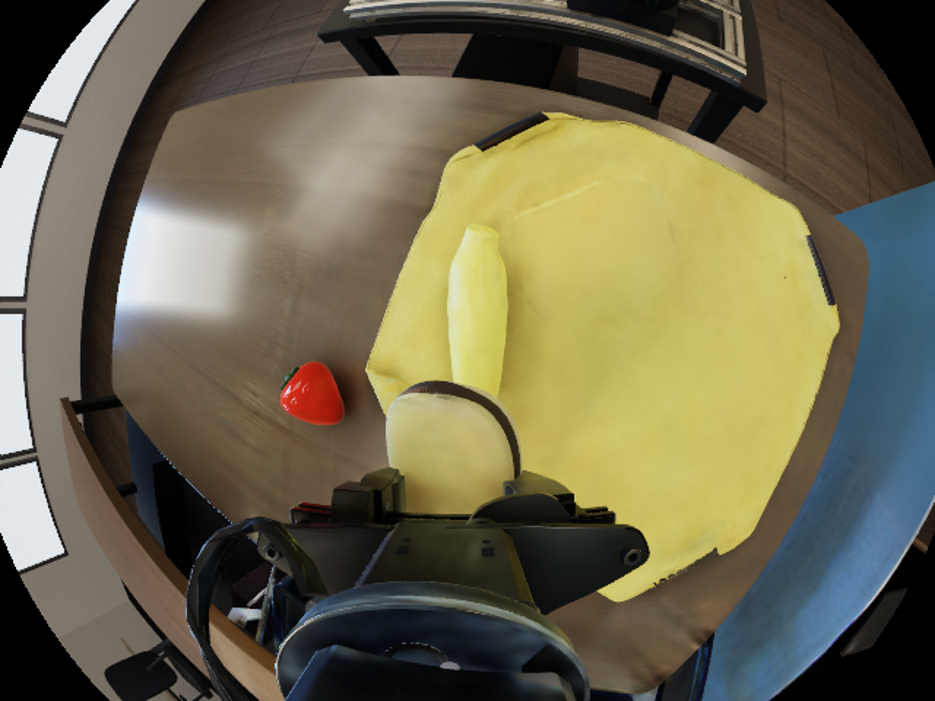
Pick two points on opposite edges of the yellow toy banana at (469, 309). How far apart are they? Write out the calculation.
Real size ~ 3.1 cm
Edge pixels: (447, 308), (506, 311)
Size in the image = sqrt((506 - 447)**2 + (311 - 308)**2) = 59 px
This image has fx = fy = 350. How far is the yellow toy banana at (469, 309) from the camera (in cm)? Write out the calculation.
Distance = focal length * real size / size in the image = 350 * 3.1 / 59 = 18.4 cm
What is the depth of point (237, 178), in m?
0.251
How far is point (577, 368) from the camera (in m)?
0.192
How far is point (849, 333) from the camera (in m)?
0.140
